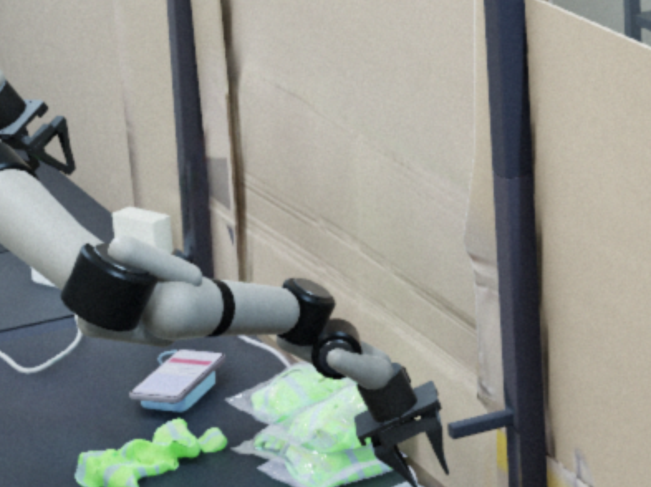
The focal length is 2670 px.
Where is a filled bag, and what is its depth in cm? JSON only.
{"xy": [302, 462], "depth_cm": 335.0}
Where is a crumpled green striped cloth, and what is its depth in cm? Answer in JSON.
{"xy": [151, 461], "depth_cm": 343.7}
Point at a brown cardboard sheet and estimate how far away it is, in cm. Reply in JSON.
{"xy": [577, 139], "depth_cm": 279.3}
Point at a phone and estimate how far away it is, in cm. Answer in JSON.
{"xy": [166, 381], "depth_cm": 363.0}
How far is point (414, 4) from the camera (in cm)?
321.2
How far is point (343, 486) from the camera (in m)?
3.366
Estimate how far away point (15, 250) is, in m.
2.855
